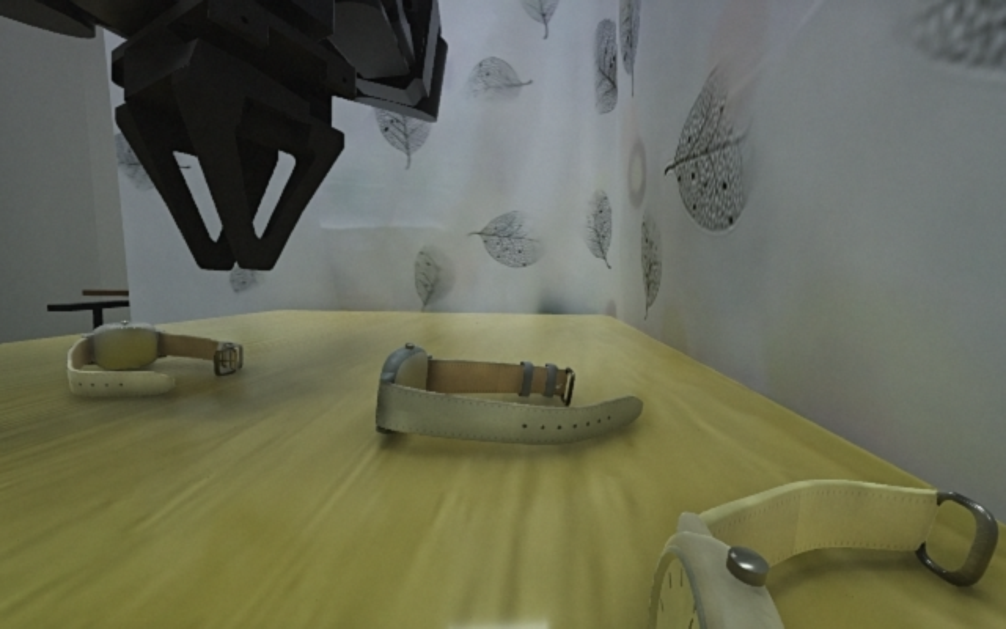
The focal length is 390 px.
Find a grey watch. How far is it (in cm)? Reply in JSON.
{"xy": [429, 387], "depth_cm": 17.4}
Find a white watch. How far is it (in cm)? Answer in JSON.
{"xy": [117, 349], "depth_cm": 24.9}
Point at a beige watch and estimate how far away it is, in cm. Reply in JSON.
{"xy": [769, 530], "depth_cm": 7.2}
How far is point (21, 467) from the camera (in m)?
0.12
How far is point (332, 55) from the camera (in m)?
0.18
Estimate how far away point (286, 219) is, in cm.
19.1
